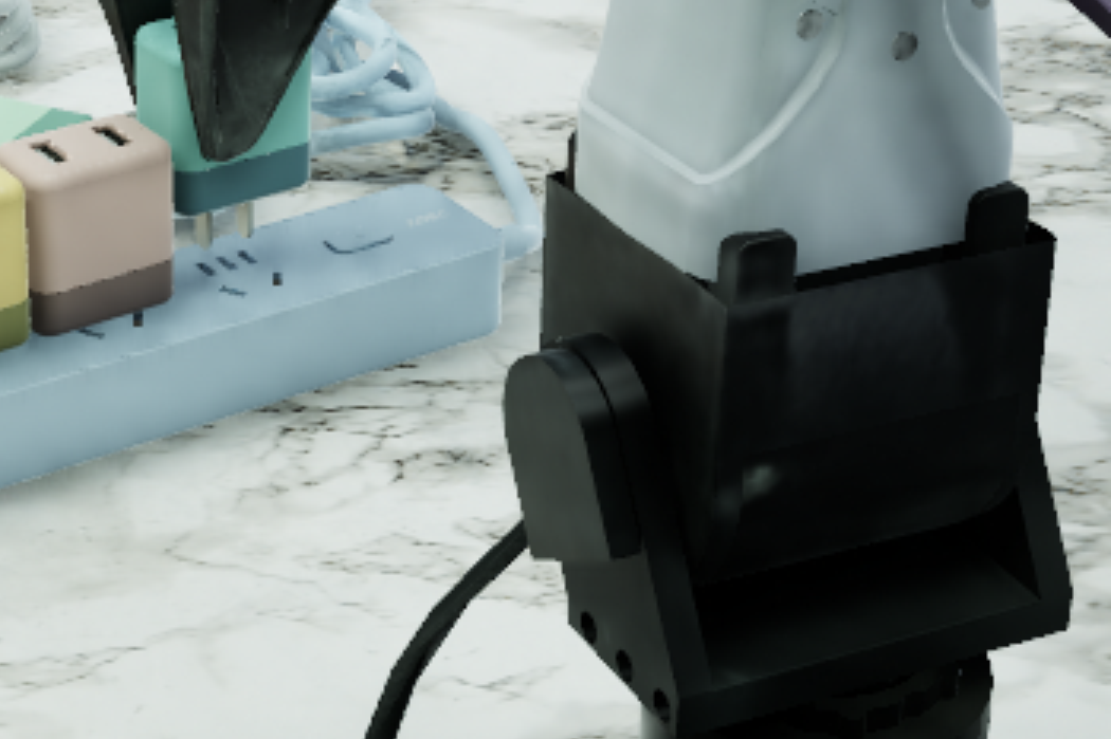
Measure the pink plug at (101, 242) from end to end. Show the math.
Real size: about 5.0 cm
Endpoints: (76, 124), (117, 316)
Size in pixels = sqrt((117 - 76)^2 + (316 - 124)^2) = 196 px
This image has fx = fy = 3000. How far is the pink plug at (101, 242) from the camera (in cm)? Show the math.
Depth = focal length * real size / size in pixels = 3000 * 5.0 / 196 = 76.5 cm
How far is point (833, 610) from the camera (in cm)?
53.4
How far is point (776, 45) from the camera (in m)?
0.480
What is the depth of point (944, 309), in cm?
50.7
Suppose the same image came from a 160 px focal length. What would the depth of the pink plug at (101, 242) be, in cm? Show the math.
Depth = focal length * real size / size in pixels = 160 * 5.0 / 196 = 4.1 cm
